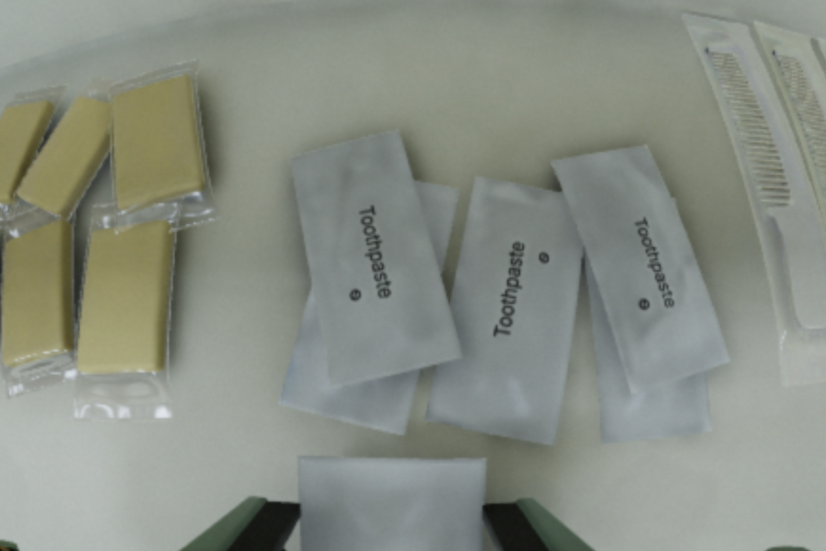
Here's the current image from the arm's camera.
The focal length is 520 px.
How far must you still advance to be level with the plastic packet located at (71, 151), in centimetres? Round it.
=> 7
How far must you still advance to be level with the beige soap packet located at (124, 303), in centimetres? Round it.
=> 5
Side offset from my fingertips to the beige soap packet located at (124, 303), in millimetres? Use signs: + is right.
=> -90
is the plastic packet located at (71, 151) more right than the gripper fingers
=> no
